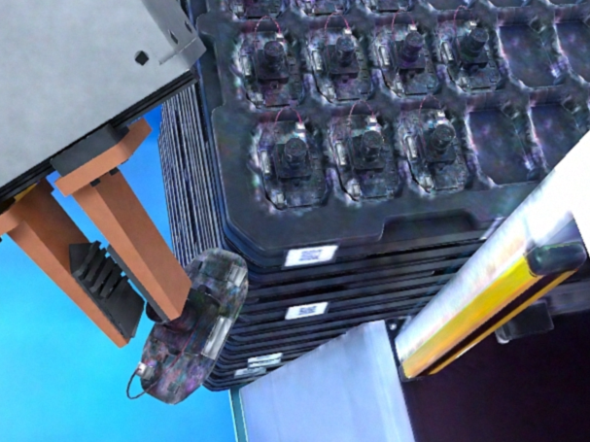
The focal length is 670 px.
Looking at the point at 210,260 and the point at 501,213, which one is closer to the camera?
the point at 210,260

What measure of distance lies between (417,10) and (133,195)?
0.330m

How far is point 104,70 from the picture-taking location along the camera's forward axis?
210 millimetres

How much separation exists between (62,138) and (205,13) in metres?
0.302

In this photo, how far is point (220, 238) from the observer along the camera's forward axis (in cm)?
44.6

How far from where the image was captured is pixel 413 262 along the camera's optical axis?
1.596 feet

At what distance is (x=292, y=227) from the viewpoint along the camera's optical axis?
1.367 feet

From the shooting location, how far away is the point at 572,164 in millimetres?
309

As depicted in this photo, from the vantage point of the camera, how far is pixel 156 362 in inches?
11.50

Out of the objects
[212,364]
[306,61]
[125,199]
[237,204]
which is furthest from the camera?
[306,61]

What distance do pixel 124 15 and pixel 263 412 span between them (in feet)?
1.868

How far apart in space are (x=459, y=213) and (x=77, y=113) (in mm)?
290

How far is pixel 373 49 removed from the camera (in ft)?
1.606

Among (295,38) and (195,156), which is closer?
(295,38)

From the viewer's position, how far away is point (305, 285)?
47.7 centimetres

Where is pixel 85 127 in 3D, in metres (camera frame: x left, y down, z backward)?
(0.067, -0.030, -0.217)

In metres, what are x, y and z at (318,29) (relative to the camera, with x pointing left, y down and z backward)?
(-0.017, -0.142, -0.493)

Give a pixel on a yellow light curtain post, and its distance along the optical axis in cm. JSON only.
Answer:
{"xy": [544, 267], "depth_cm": 34.5}
